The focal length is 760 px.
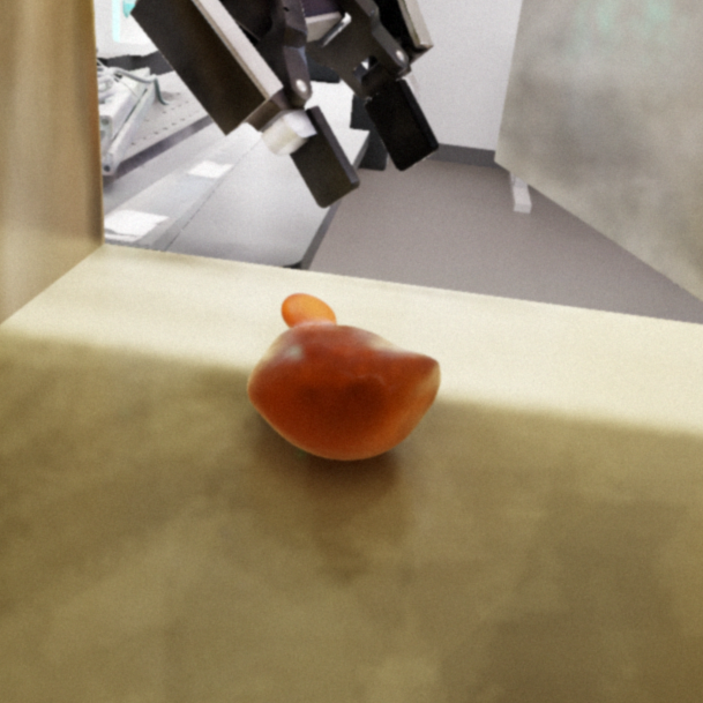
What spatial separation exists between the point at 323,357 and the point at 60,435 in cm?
6.7

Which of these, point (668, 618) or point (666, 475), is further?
point (666, 475)

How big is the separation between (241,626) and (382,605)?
0.087 ft

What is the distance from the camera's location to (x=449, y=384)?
224 mm

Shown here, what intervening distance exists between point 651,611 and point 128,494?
11.0cm

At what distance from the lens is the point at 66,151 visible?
0.841 feet

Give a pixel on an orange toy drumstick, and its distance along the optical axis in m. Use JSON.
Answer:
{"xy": [312, 366], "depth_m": 0.168}

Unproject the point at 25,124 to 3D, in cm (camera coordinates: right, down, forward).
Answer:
(-9.8, -6.8, 22.7)

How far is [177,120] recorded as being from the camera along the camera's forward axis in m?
0.701

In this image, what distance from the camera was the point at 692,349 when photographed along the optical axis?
266 mm

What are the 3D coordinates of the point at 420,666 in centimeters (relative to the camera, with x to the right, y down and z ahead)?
(1.2, 5.4, 13.1)

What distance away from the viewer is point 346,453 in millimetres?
169

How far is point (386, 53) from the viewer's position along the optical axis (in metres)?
0.337

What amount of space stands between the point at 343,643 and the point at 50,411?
3.91 inches

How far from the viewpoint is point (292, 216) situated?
0.497 m

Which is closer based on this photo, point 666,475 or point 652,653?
point 652,653

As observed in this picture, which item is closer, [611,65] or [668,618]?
[668,618]

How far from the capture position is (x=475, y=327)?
26.4cm
